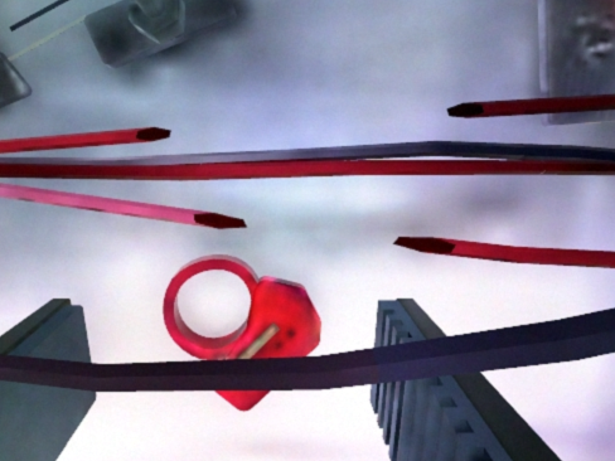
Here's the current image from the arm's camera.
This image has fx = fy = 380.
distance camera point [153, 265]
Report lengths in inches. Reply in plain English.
Close to 4.2 inches.
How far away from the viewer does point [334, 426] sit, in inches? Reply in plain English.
Maybe 4.7 inches.
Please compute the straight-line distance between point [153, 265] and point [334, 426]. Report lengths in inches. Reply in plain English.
3.0 inches or so.
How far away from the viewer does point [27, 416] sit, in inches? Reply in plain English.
Roughly 2.1 inches.
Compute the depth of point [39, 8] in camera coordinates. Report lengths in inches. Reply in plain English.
About 3.7 inches from the camera.
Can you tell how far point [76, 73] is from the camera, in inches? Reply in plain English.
3.9 inches from the camera.
